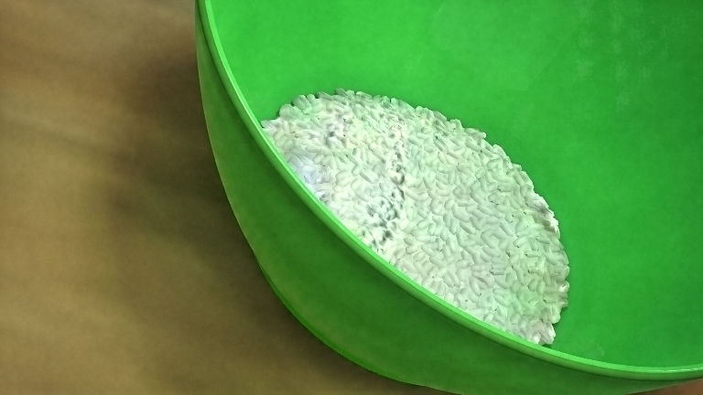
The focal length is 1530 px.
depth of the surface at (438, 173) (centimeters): 39.3
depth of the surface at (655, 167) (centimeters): 39.6
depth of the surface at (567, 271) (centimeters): 39.3
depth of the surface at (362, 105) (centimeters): 39.9
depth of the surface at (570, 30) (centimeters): 40.7
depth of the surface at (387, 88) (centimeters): 40.9
